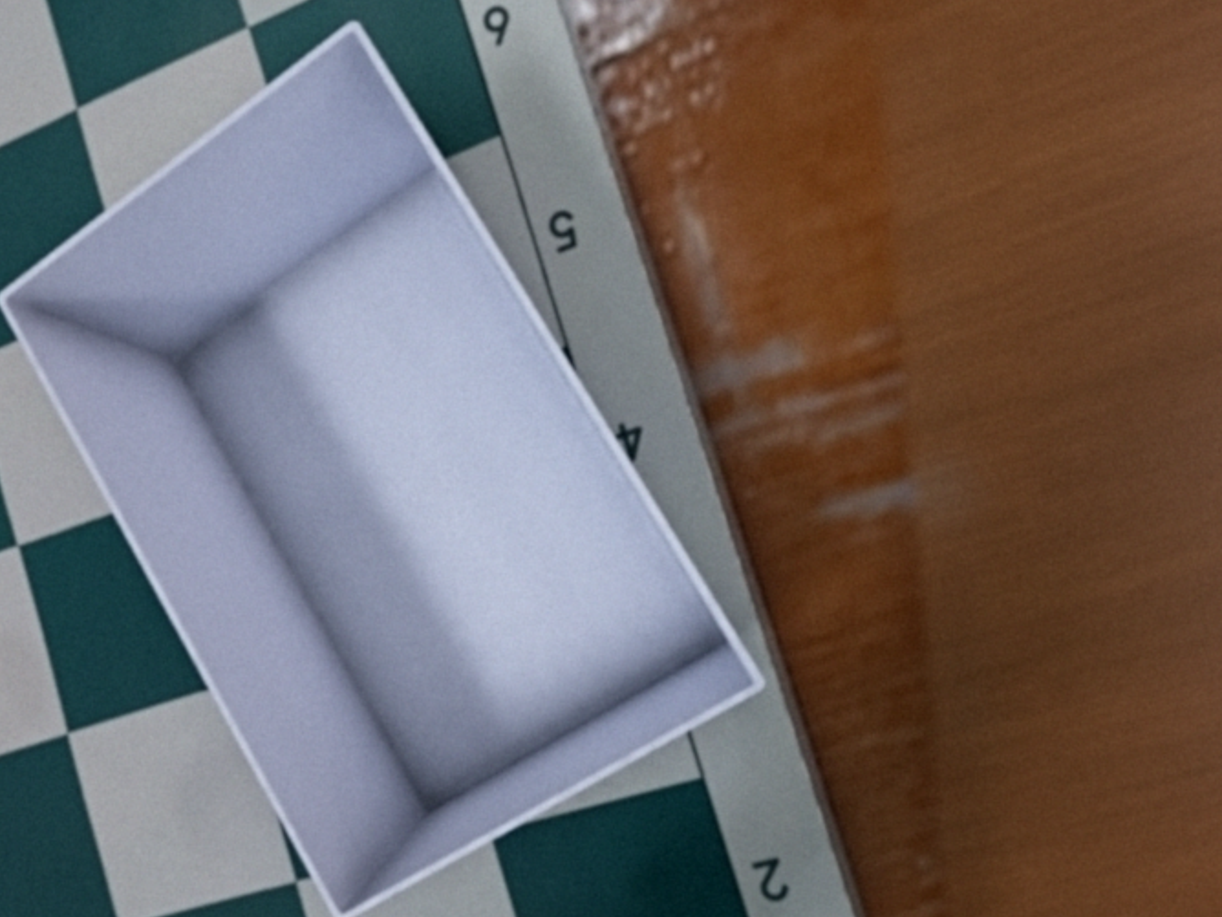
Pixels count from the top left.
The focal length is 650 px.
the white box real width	10.6 centimeters.
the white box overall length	15.1 centimeters.
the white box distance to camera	17.1 centimeters.
